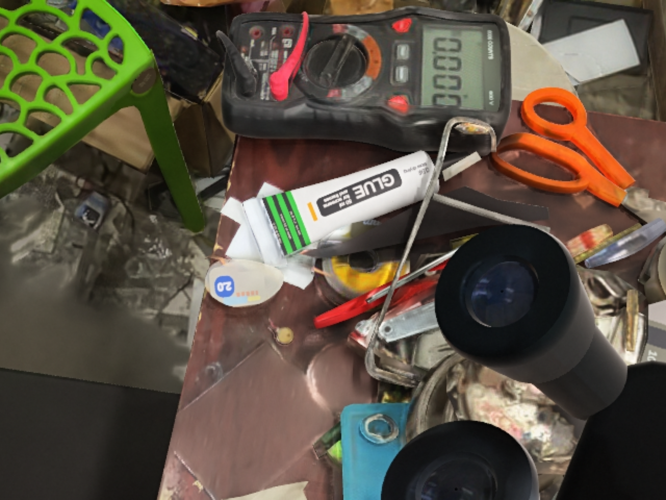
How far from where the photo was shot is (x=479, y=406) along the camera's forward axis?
0.477 metres

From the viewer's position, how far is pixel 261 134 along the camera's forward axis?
0.621 meters

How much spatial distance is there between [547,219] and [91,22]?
987 mm

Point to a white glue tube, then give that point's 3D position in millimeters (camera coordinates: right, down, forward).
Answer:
[400,176], at (43, -47, 600)

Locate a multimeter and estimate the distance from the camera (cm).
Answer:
(399, 66), 60.0 cm

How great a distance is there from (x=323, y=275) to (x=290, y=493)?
133 mm

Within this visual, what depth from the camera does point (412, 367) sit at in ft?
1.841

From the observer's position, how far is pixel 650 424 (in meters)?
0.284

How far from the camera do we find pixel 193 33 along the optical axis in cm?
149.2

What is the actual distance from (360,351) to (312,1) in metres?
0.890

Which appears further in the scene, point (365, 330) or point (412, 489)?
point (365, 330)

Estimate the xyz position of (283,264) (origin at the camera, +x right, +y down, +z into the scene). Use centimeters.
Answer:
(-3.1, 0.9, 59.9)

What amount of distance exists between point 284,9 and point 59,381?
2.055ft

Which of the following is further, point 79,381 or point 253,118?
point 79,381

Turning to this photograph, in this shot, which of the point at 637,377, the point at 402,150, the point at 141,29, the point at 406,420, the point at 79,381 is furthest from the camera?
the point at 141,29

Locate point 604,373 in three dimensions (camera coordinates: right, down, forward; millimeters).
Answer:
(80, 37, 279)

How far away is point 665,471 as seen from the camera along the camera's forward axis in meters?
0.276

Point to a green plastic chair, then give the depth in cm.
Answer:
[146, 94], 110.0 cm

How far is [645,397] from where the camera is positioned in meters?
0.289

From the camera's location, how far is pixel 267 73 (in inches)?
23.91
